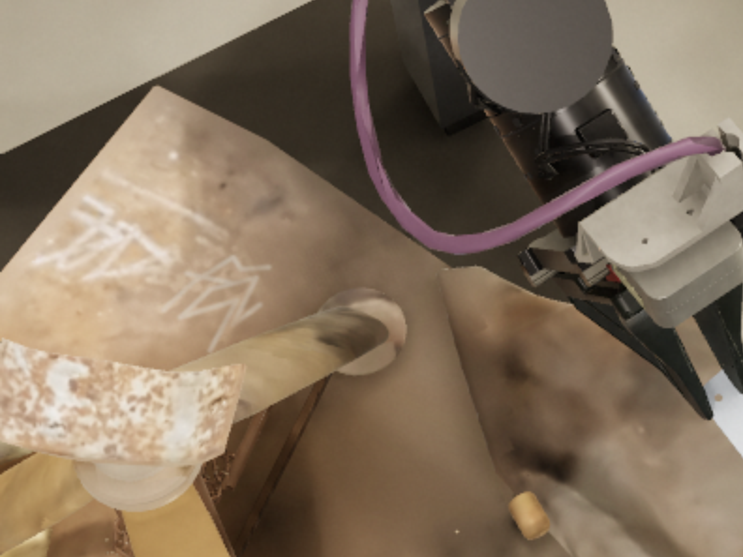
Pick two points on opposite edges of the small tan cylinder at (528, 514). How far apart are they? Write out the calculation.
Physical span ≈ 2.0 cm
Opposite edges: (517, 495), (541, 536)
Span in the image = sqrt((541 - 517)^2 + (536 - 495)^2) = 48 px
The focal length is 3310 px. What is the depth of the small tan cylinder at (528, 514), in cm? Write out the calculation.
Distance = focal length * physical span / span in the image = 3310 * 2.0 / 48 = 137.9 cm
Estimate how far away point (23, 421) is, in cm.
118.1
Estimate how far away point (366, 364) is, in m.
1.46
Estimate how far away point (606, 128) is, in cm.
127.0
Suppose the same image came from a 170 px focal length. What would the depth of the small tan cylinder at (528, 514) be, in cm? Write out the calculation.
Distance = focal length * physical span / span in the image = 170 * 2.0 / 48 = 7.1 cm
